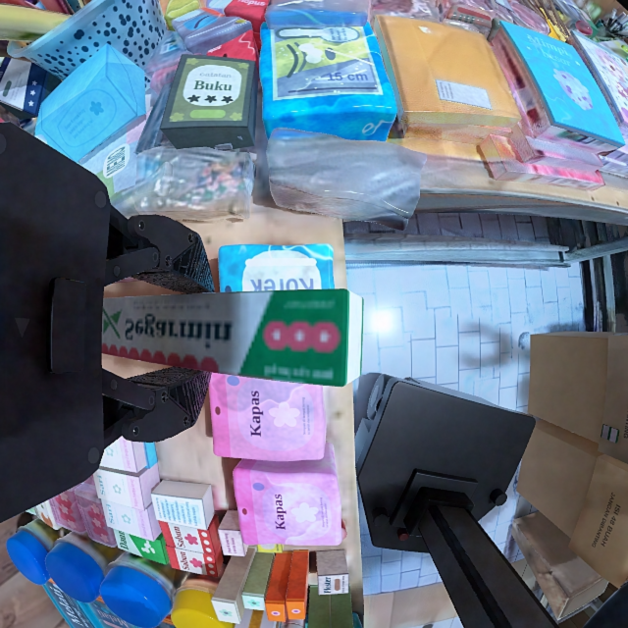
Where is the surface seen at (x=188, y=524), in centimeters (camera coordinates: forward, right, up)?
(30.8, -15.7, -26.5)

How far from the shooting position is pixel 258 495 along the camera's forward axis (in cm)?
27.3

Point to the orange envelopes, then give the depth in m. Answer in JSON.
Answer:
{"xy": [463, 74], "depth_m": 0.283}

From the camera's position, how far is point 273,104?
27.5 centimetres

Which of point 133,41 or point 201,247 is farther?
point 133,41

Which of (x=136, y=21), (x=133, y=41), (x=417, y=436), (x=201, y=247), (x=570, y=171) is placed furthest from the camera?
(x=417, y=436)

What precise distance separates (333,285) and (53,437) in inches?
9.70

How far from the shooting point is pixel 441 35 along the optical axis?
28.5 centimetres

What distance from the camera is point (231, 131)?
0.290m

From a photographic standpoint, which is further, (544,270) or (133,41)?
(544,270)

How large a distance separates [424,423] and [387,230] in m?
0.726

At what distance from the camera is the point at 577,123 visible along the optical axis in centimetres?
23.4

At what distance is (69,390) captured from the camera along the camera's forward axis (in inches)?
2.21

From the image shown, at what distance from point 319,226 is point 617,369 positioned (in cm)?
95.8

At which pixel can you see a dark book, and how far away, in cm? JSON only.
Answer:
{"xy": [219, 89], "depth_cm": 28.2}

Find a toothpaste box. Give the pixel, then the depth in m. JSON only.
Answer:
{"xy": [260, 326], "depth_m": 0.149}

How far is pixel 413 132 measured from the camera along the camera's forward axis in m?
0.345

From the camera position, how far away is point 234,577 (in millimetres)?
278

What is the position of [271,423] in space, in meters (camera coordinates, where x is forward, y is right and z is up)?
(0.278, -0.040, -0.102)

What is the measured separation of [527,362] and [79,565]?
155.6 cm
